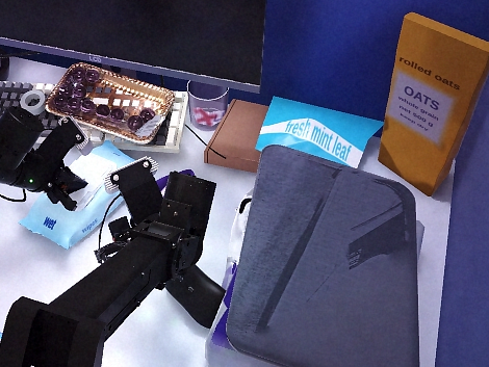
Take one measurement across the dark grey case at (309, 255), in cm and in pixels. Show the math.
Physical span ~ 25.6 cm
Edge pixels: (240, 255), (417, 255)
Span in pixels = 417 - 240 = 177 px
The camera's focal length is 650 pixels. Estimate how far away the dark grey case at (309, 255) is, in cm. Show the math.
Depth = focal length * physical span / span in pixels = 650 * 25.6 / 177 = 94.0 cm
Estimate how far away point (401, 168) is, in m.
1.18
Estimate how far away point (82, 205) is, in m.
1.10
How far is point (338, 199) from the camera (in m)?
1.02
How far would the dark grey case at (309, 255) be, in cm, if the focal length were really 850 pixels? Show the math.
Depth = focal length * physical span / span in pixels = 850 * 25.6 / 177 = 122.9 cm
